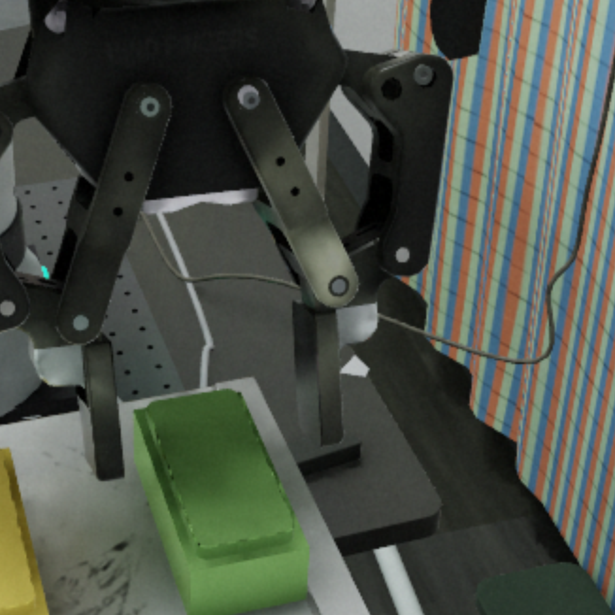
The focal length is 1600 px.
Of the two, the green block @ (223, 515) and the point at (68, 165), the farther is the point at (68, 165).
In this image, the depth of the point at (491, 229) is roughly 2.27 m.
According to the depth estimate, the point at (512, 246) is 2.25 m from the camera.
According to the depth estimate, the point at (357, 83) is 0.42 m from the camera.
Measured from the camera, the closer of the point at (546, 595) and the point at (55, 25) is the point at (55, 25).
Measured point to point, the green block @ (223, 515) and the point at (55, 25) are 0.13 m apart.
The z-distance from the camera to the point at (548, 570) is 2.16 m.
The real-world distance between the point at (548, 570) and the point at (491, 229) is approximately 0.48 m.
